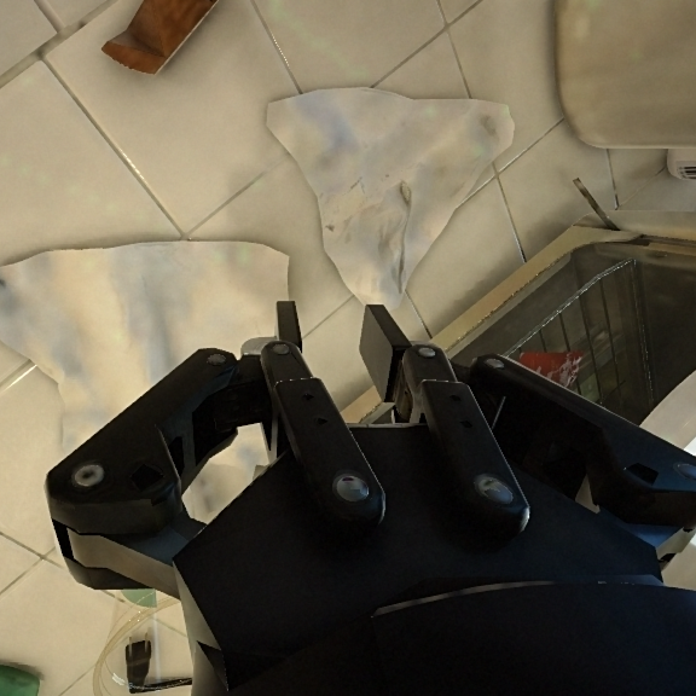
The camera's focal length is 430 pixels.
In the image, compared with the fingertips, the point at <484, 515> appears lower.
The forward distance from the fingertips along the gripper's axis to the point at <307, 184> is 147mm.
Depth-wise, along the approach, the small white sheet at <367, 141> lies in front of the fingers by 152mm.
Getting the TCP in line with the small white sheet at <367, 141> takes 47mm to the right and 57mm up.
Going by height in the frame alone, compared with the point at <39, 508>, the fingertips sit higher.
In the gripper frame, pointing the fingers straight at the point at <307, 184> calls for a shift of 7mm to the right and 32mm up.
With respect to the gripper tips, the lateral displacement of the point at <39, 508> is 182mm to the left.
